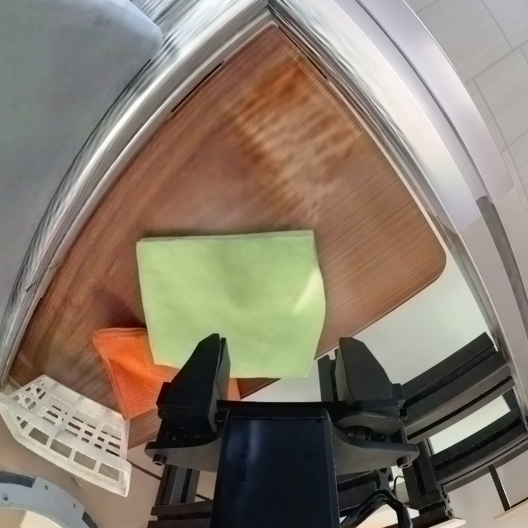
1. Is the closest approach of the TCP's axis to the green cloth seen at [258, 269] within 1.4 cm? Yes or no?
no
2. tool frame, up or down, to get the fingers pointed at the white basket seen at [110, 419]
down
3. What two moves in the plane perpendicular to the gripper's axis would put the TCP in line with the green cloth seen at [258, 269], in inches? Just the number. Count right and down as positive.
-0.5, -0.9
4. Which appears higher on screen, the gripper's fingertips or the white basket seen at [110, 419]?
the gripper's fingertips
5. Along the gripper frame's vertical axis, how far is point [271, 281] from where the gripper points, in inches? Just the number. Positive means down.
-0.6
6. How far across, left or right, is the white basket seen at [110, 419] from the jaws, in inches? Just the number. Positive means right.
-7.2
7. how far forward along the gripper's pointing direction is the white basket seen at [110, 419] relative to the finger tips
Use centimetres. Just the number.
3.3
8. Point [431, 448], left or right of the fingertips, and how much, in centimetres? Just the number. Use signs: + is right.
+19.4
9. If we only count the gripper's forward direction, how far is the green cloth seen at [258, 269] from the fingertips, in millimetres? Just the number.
34
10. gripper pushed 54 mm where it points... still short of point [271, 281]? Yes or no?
no
